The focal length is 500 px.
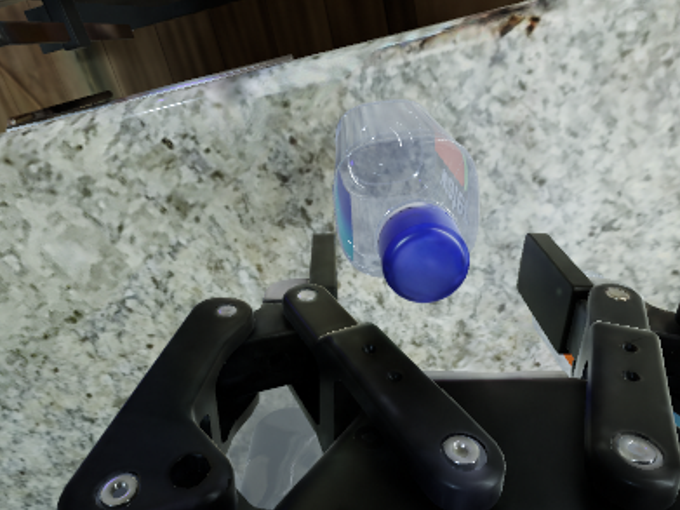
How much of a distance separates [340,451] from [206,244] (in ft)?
0.98

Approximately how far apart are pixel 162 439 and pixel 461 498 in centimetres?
4.6

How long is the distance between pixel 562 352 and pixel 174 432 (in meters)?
0.10

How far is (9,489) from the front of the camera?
46.7 centimetres

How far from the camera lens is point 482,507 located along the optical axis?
7.0 cm

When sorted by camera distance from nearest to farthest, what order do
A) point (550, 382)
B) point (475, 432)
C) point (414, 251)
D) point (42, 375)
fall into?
point (475, 432)
point (550, 382)
point (414, 251)
point (42, 375)

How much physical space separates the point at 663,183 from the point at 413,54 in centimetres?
19.6

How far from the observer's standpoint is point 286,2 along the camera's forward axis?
3.674 ft

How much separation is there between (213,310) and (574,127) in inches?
11.74

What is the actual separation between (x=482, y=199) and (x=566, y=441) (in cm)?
28.2

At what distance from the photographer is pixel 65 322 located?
39.2 cm

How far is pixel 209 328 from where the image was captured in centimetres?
10.8

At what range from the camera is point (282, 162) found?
13.34 inches

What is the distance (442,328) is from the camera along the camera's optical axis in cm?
39.4

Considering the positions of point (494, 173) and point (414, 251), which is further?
point (494, 173)

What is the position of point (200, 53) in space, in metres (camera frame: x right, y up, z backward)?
(-0.323, 0.469, -1.165)

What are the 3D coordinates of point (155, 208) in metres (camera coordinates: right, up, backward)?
(-0.129, 0.033, -0.353)

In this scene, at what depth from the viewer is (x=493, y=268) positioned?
0.37 metres

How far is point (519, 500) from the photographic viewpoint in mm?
74

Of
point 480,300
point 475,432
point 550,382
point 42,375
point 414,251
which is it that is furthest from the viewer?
point 42,375

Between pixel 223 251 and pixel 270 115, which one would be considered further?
pixel 223 251

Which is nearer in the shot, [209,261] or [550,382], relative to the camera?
[550,382]

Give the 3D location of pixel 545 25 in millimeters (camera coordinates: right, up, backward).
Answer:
(125, 140, -303)
